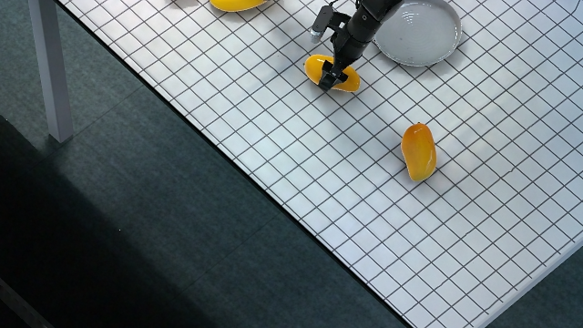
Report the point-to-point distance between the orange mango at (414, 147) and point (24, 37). Just about 4.9 feet.
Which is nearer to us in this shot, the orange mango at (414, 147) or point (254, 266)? The orange mango at (414, 147) is in front.
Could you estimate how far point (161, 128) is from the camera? Estimated at 16.8 feet.
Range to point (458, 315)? Roughly 13.0 feet from the viewpoint.
